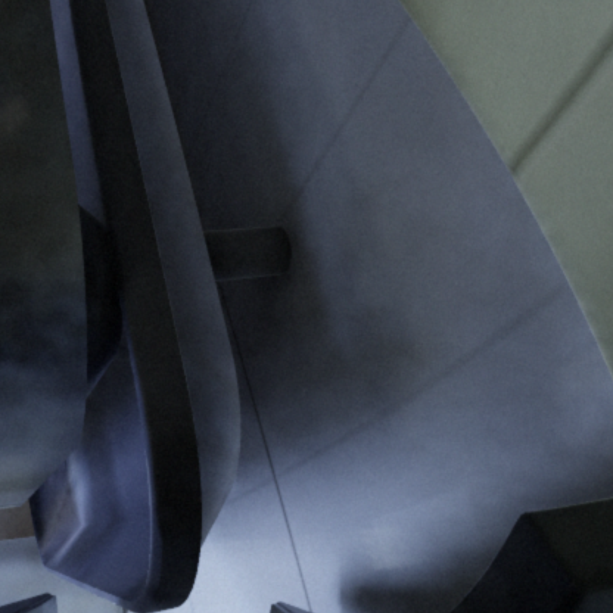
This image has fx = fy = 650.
Q1. What distance is the spot at pixel (509, 277) from the camera at? (in centimeters) Roughly is fine.
A1. 10 cm

Q2. distance from camera to the spot at pixel (375, 479)? (in centimeters) Roughly is fine.
A2. 14 cm

Q3. Depth-wise, the spot at pixel (212, 599) or the spot at pixel (606, 201): which comes first?
A3. the spot at pixel (606, 201)

Q4. Does the spot at pixel (528, 6) or the spot at pixel (109, 565) sit farther from the camera?
A4. the spot at pixel (109, 565)

Q5. Estimate how far from the lens the spot at pixel (504, 581) is. (in centimeters) Roughly is fine.
A5. 6 cm

Q6. Give me the direct distance from the spot at pixel (212, 599) to the spot at pixel (375, 479). (in centimeters) Roughly is fine.
A6. 13 cm

Q7. Checking: how far is the spot at pixel (109, 565) from the spot at pixel (528, 6)? (in centimeters) Roughly is fine.
A7. 17 cm

